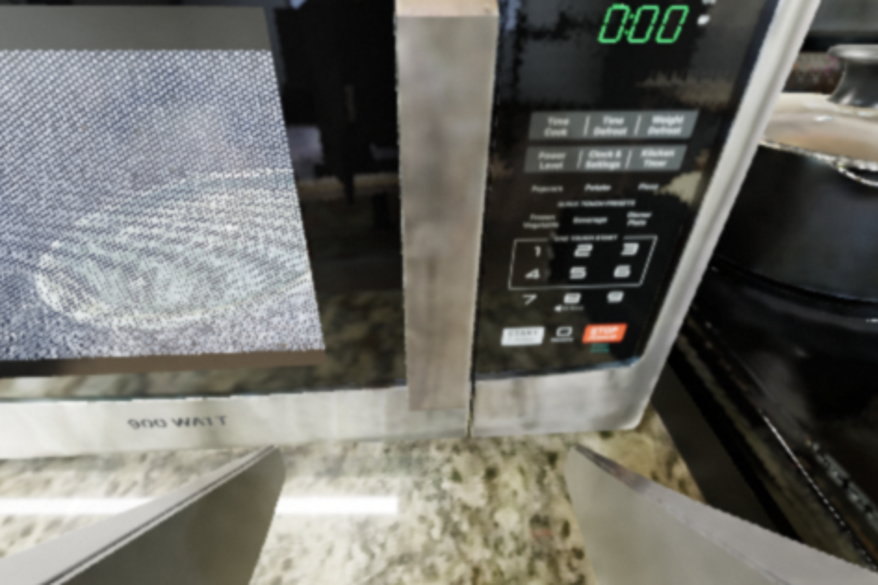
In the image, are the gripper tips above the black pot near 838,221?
no
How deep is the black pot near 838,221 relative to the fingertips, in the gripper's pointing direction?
approx. 6.3 inches
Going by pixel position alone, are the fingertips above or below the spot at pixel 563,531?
above
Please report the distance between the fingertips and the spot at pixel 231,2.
approx. 5.4 inches
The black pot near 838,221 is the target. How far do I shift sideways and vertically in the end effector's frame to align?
9.7 inches right / 0.4 inches down
